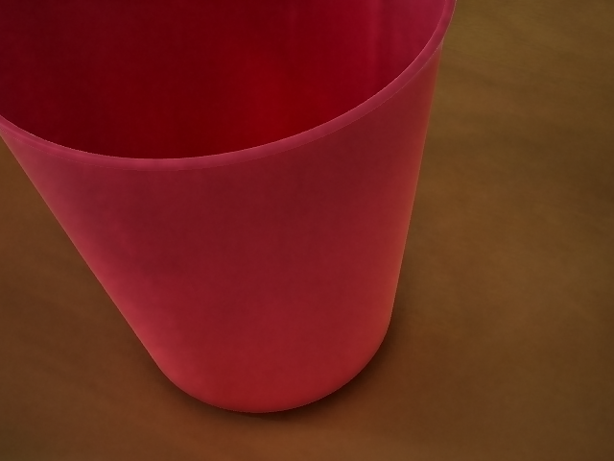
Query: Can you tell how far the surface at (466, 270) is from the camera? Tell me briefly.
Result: 19.4 centimeters.
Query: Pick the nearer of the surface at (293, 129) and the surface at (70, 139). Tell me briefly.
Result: That would be the surface at (70, 139).
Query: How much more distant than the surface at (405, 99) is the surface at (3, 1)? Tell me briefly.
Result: Approximately 2.5 centimeters.
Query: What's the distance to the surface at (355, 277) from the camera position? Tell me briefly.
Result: Approximately 14.2 centimeters.
